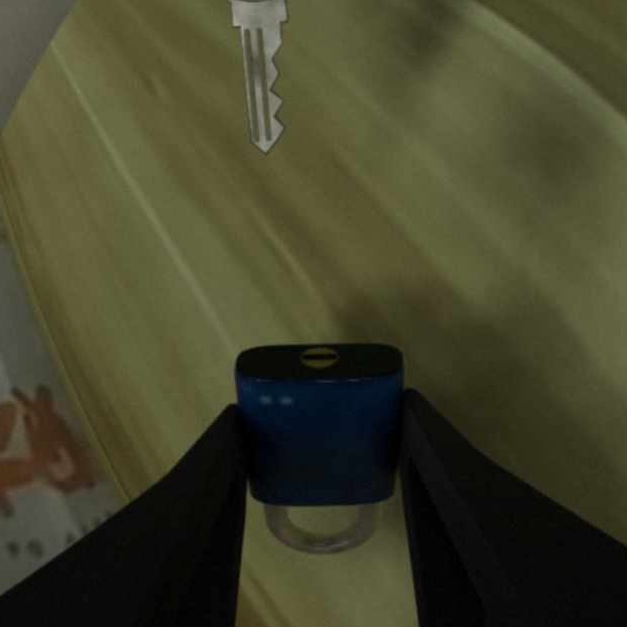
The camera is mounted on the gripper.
What is the direct line distance between the silver key at <264, 12> and the spot at pixel <269, 605>? Report lengths in millimetres.

211

Estimate how far the blue padlock at <331, 398> lies from the spot at pixel <529, 93> in the physical scene. Report lengths in millimetres.

112

Say the depth of the blue padlock at <331, 398>. Report lengths in millimetres.

100

The spot at pixel <466, 77> or the silver key at <264, 12>: which one is farther away from the camera?

spot at pixel <466, 77>

